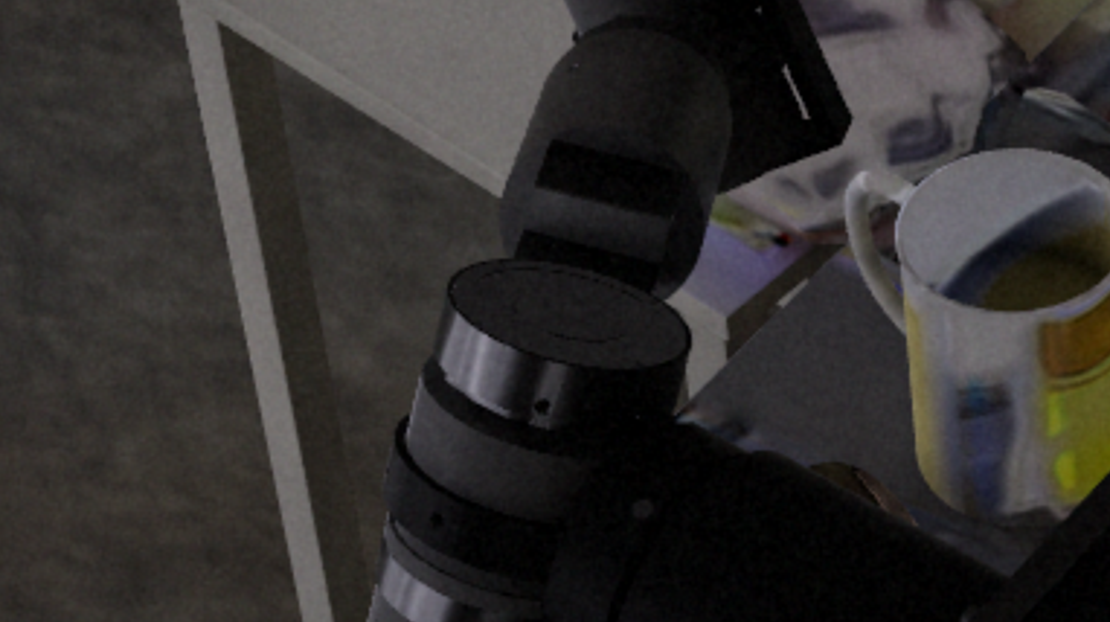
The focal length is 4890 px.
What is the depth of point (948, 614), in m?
1.778
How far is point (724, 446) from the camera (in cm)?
187.2
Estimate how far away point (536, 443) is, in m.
1.864
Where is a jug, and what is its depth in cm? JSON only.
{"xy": [1044, 335], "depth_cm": 232.3}
